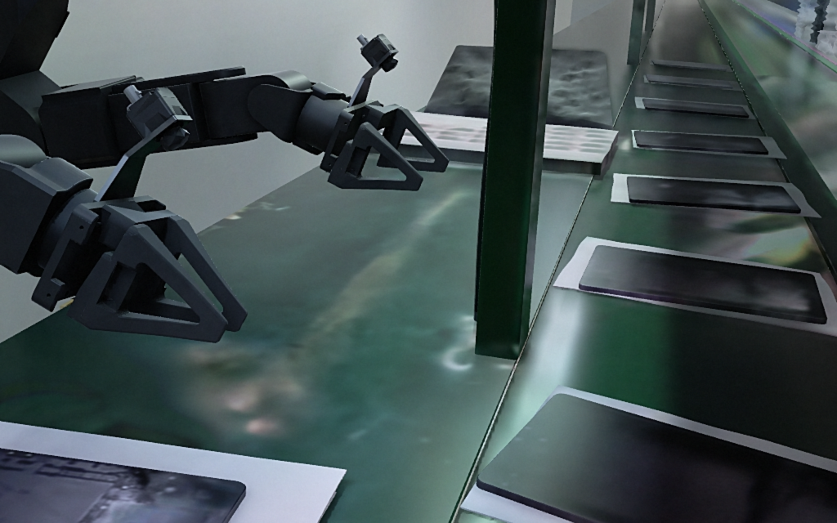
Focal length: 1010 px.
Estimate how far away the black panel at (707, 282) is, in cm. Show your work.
Real size ~ 23.4 cm
Opposite edges: (586, 266), (822, 299)
Size in pixels = sqrt((822 - 586)**2 + (299 - 266)**2) = 238 px
Depth = focal length * real size / size in pixels = 1010 * 23.4 / 238 = 99.3 cm
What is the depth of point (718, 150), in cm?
176.1
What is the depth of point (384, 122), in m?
1.051
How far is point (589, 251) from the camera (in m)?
1.131
